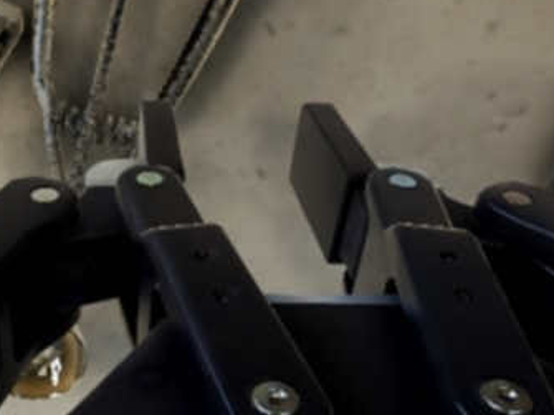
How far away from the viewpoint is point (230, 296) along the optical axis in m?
0.088

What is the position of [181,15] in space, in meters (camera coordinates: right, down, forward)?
(-0.030, -0.058, 0.207)

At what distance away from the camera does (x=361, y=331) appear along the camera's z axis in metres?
0.097

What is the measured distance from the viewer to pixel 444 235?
10.8 centimetres

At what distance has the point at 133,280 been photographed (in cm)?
12.3

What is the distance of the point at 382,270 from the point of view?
0.113 m

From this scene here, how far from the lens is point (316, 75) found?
0.732 feet

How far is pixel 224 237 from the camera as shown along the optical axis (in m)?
0.100

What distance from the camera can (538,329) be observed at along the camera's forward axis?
137 mm

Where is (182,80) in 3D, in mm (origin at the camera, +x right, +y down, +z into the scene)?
(-28, -37, 200)

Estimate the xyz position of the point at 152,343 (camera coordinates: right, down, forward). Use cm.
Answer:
(-1.6, 1.8, 8.8)

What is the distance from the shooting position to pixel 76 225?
0.114 metres
